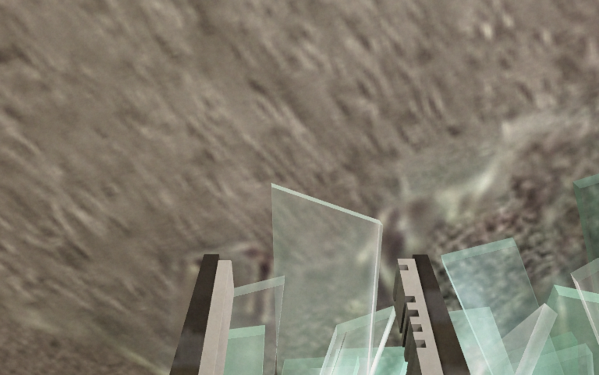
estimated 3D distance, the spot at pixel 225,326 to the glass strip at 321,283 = 35 mm
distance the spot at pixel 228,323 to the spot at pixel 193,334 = 16 mm
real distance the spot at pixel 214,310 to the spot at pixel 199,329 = 6 mm
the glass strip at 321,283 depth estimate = 150 mm
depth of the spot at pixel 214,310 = 119 mm
